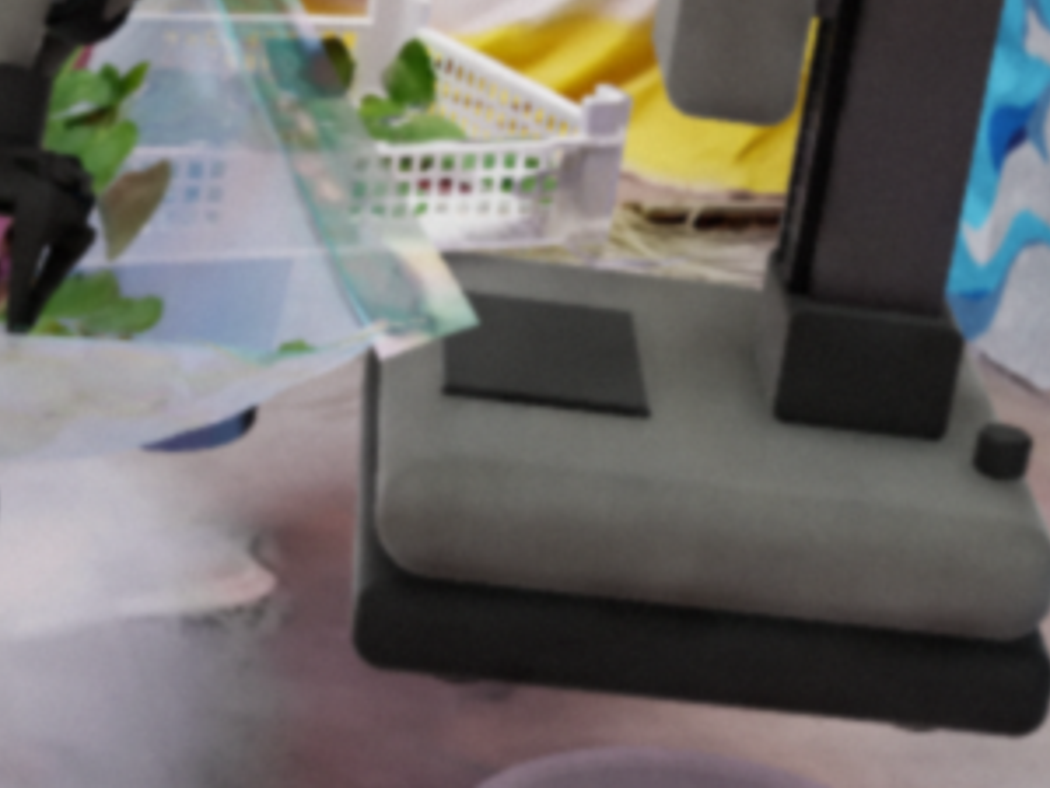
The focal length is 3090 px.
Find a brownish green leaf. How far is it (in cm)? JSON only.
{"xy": [127, 194], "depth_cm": 185.5}
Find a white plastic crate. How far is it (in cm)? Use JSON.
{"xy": [579, 159], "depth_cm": 247.2}
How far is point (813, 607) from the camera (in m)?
2.104
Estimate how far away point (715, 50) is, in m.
2.114
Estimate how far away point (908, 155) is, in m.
2.188
